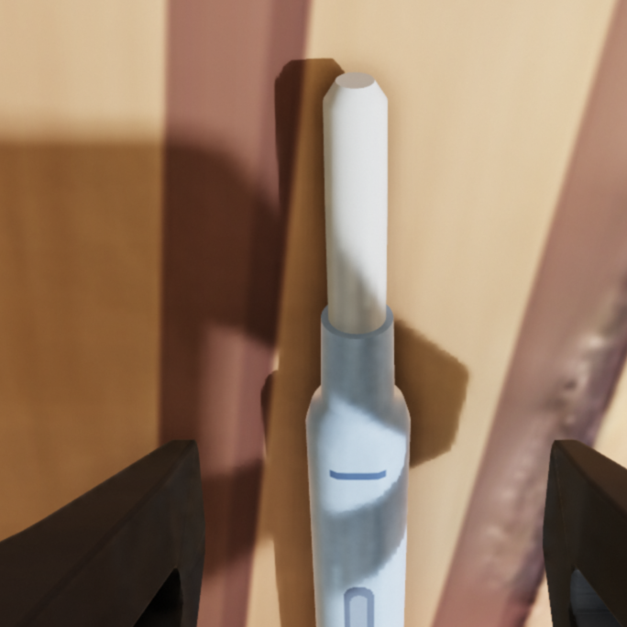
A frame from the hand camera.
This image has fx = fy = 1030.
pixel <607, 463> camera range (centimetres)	9.7
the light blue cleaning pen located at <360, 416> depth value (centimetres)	11.4
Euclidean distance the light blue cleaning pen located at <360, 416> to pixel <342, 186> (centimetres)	2.8
